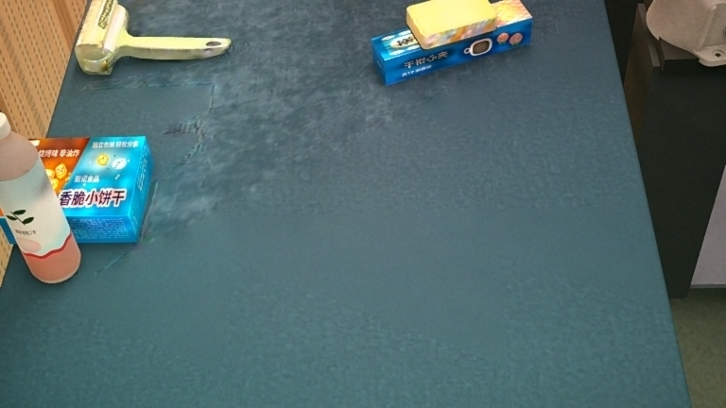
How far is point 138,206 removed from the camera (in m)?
1.312

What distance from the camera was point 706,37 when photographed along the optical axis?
142.2cm

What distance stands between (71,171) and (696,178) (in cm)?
94.2

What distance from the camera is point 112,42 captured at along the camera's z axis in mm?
1500

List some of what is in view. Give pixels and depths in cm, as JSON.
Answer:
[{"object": "yellow sponge", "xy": [469, 17], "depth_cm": 143.7}]

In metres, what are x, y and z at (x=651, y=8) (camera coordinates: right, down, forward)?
(0.409, -0.277, 1.485)

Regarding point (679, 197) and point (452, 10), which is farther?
point (679, 197)

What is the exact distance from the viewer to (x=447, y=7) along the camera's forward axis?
4.772 ft

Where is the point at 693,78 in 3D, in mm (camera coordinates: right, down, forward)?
(466, -177, 1479)

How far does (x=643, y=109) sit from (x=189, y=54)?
66.7 centimetres

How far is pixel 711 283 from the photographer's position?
1.894 metres

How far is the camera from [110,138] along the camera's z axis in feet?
4.442

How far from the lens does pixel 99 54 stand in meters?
1.489

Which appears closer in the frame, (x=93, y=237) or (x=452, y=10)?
(x=93, y=237)

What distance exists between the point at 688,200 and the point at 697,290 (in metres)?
0.465

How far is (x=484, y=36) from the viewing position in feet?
4.808

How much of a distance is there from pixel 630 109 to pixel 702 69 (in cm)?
19.7
